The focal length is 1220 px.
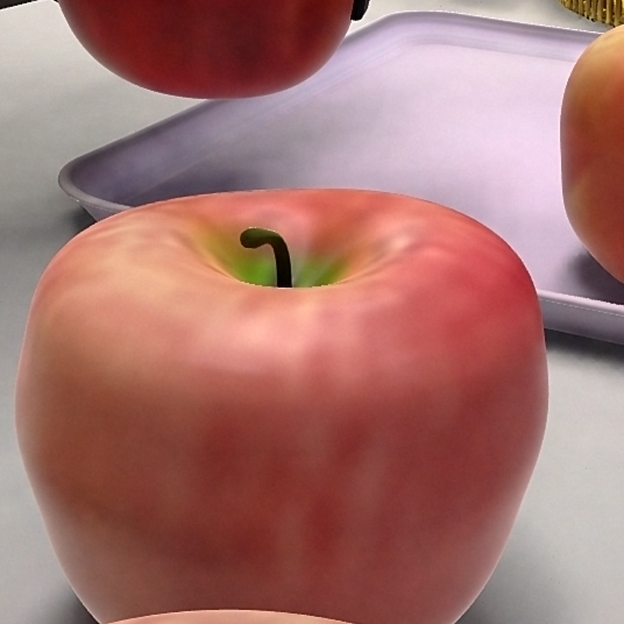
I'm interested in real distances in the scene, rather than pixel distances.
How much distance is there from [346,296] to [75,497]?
44mm

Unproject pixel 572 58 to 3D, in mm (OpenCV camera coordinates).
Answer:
(121, -118, 554)

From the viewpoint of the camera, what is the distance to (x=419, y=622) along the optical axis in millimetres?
169

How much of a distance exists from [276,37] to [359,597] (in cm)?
18.4

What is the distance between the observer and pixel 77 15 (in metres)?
0.32

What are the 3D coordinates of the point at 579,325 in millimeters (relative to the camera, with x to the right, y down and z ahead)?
(66, 3, 296)

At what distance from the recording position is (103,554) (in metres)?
0.16

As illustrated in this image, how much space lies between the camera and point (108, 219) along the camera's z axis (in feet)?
0.61

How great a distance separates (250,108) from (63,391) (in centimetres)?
30.0

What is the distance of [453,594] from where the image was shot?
6.75 inches

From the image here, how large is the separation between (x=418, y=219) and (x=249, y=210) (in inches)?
1.06

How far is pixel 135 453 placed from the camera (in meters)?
0.15

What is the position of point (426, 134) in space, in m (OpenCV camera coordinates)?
(0.042, -0.065, 0.443)

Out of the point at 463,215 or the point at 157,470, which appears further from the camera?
the point at 463,215

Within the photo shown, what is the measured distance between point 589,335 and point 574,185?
3.9cm

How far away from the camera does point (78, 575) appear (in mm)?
173

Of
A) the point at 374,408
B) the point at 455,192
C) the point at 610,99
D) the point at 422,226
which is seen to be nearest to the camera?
the point at 374,408

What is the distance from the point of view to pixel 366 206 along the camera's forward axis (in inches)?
7.42

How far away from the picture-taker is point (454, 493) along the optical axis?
0.16 m

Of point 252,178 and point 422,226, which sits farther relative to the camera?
point 252,178

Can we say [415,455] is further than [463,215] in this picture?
No

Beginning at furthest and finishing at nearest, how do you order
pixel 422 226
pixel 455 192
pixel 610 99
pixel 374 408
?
pixel 455 192, pixel 610 99, pixel 422 226, pixel 374 408
